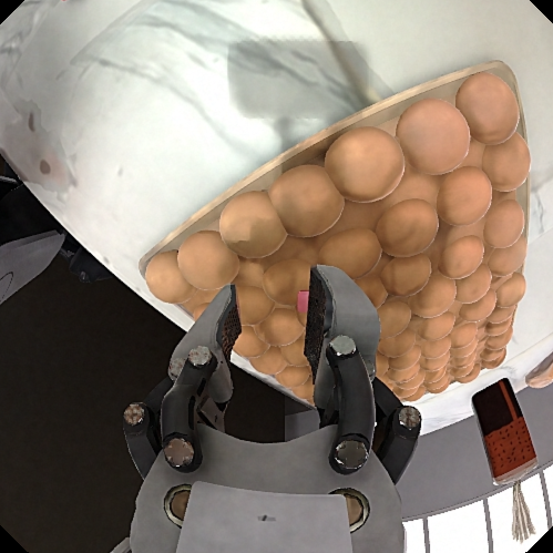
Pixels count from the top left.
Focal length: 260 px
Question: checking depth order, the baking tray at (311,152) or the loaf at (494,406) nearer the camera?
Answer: the baking tray

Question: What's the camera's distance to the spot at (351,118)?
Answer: 11.9 centimetres

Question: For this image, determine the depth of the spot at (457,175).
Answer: 13.0 centimetres

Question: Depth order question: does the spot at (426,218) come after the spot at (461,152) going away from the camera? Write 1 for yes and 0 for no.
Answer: 1

